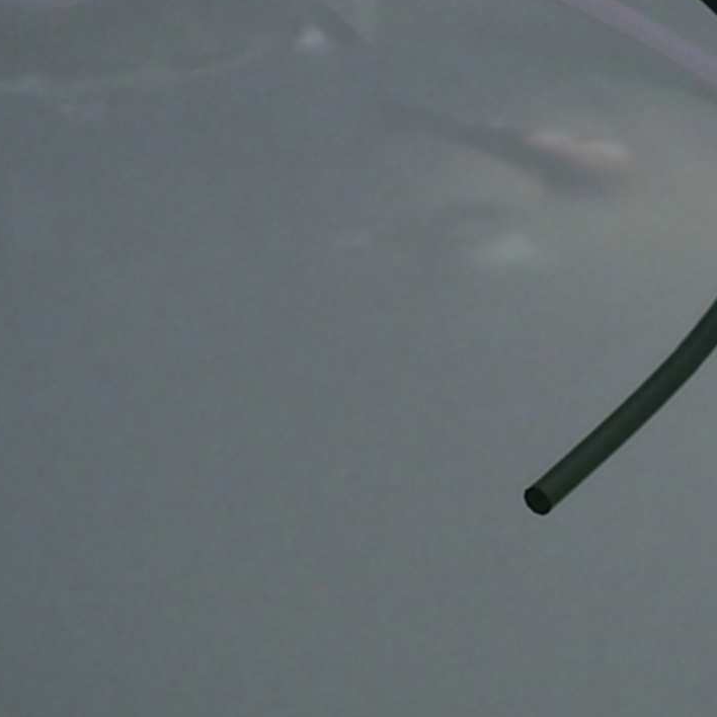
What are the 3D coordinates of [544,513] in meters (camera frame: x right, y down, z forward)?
(0.026, 0.022, 0.569)

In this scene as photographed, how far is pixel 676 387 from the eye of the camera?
1.936ft

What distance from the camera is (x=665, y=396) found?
588 millimetres

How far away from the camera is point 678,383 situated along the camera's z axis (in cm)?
59.0

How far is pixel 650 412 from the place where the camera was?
58.5 centimetres

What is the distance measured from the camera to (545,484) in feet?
1.864

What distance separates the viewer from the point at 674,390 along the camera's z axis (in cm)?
59.0

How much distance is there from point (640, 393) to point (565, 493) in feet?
0.079

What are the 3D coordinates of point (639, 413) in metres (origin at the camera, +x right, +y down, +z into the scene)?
(0.040, 0.008, 0.583)

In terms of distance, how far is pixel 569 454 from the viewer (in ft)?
1.884

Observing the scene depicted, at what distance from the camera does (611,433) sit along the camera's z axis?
57.8 cm

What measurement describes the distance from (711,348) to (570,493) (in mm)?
40

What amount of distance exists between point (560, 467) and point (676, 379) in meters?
0.029

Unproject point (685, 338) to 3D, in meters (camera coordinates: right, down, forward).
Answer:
(0.048, -0.003, 0.598)

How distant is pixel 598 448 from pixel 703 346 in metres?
0.030

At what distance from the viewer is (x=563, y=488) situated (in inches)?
22.43

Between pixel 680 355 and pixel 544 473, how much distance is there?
0.034 m
